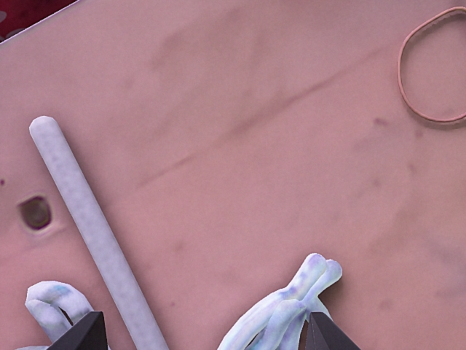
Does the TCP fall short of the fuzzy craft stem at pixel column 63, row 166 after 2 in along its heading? no
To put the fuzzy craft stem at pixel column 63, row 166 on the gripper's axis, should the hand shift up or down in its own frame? Move up.
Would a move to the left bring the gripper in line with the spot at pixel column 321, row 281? no
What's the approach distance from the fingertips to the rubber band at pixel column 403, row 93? 4.5 cm more.
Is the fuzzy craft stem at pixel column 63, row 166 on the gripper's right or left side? My answer: left.
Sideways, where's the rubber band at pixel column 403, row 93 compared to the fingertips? I'd say 5.5 cm to the right.
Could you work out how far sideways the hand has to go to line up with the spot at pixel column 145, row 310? Best guess: 1.7 cm to the left.
